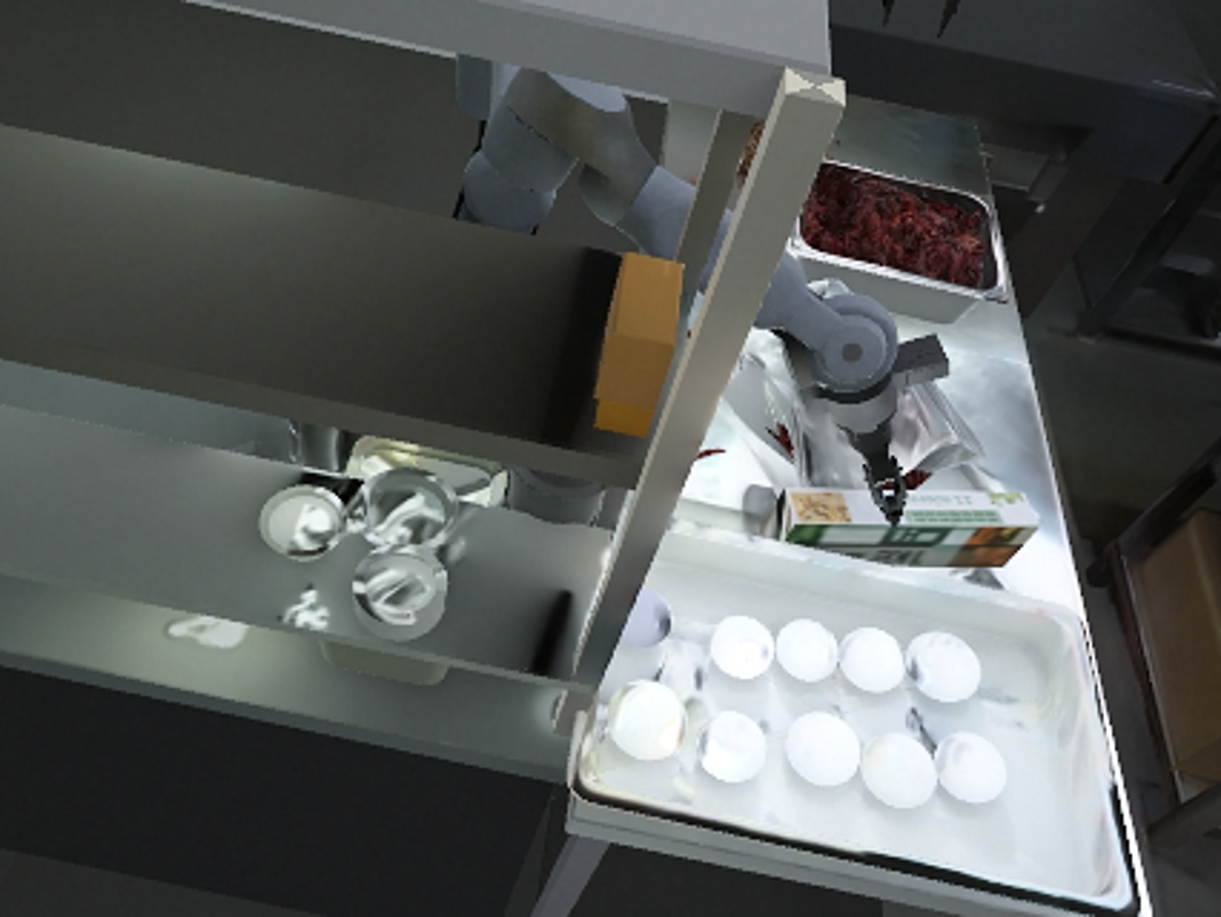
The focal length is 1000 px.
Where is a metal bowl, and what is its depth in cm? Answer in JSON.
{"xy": [405, 500], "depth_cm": 104.0}
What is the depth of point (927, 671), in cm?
113.3
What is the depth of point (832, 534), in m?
1.202
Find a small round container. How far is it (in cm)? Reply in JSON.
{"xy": [411, 571], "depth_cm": 97.7}
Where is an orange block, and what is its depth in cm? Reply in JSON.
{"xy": [626, 356], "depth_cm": 67.7}
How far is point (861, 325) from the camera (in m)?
0.922
